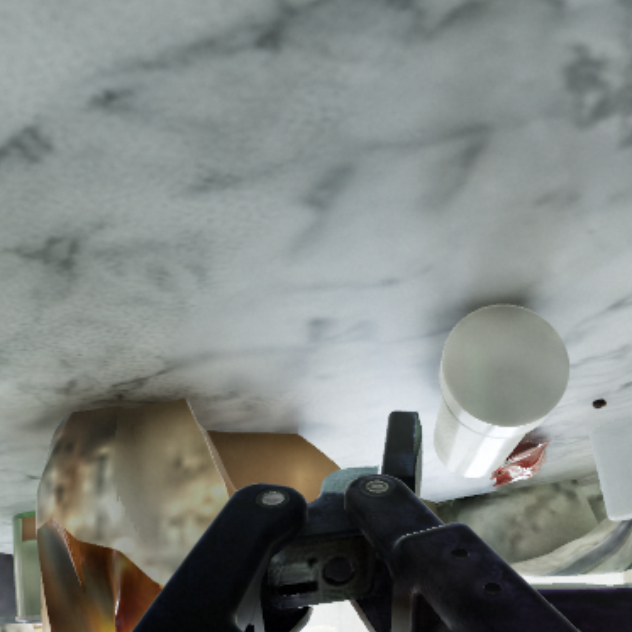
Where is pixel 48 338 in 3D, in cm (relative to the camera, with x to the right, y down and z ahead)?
(-6.9, 0.4, 16.1)

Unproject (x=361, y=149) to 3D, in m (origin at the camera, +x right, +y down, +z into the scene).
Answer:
(0.007, -0.028, 0.110)

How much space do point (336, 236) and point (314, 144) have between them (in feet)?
0.10

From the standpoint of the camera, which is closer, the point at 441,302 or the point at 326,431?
the point at 441,302

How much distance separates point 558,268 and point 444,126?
64mm

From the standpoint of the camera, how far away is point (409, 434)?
143 mm

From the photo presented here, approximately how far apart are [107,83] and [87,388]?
0.410ft

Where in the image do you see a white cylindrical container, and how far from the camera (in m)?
(463, 449), 0.198 m

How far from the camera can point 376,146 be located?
0.11 metres

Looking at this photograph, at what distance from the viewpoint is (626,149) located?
0.365ft

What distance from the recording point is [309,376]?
8.09 inches

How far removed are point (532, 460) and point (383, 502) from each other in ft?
0.77

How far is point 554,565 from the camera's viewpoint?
15.82 inches

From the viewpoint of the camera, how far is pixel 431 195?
0.12 m

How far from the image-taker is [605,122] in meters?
0.10

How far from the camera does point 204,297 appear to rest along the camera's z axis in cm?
15.2

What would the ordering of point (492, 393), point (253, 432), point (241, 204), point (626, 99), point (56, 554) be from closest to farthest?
point (626, 99), point (241, 204), point (492, 393), point (56, 554), point (253, 432)
